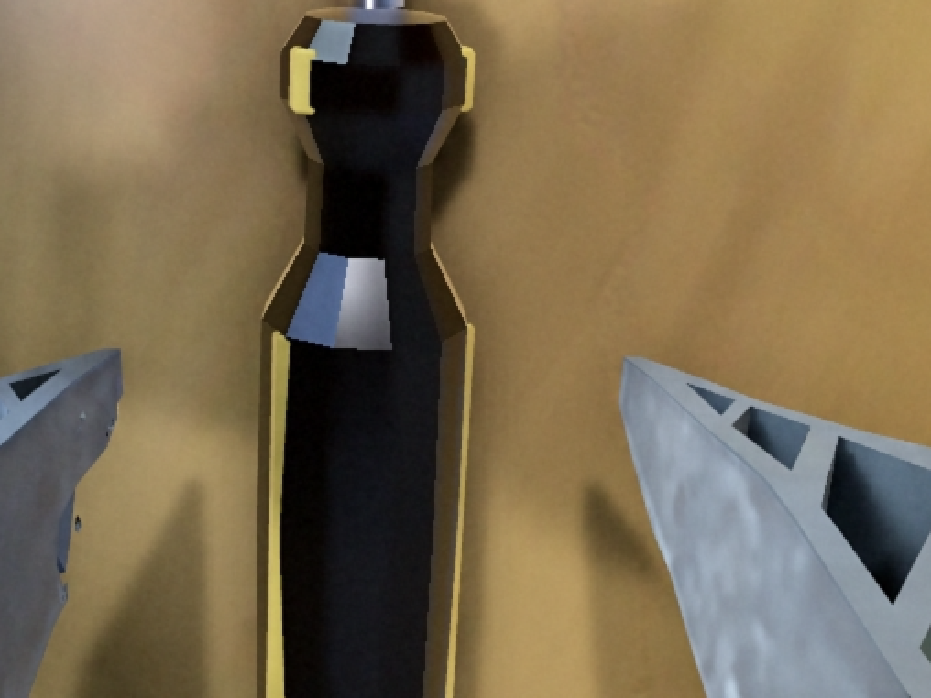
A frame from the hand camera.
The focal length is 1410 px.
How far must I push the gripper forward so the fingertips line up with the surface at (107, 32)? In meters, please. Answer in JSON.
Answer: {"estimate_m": 0.04}
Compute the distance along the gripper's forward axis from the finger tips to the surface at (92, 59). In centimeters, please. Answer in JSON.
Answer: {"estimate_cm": 4}
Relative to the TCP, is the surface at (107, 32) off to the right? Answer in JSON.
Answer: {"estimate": false}
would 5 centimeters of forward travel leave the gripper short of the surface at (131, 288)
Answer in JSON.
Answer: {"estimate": false}
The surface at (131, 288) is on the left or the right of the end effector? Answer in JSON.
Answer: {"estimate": "left"}
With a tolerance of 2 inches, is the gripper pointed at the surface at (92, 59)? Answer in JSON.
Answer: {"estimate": true}
